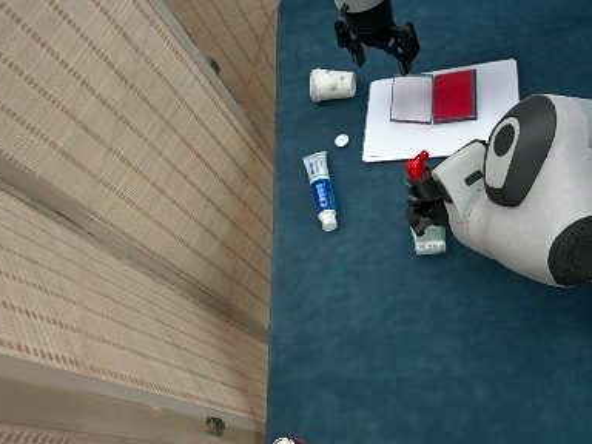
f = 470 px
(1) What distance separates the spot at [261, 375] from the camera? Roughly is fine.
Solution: 117 cm.
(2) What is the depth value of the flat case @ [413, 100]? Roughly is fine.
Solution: Depth: 98 cm.
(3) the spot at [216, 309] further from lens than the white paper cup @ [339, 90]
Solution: Yes
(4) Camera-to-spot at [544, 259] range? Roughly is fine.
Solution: It's 43 cm away.
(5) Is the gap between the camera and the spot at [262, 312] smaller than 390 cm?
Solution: Yes
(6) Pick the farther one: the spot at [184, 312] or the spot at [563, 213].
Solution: The spot at [184, 312] is further.
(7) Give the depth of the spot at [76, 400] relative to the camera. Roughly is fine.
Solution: Estimated at 48 cm.
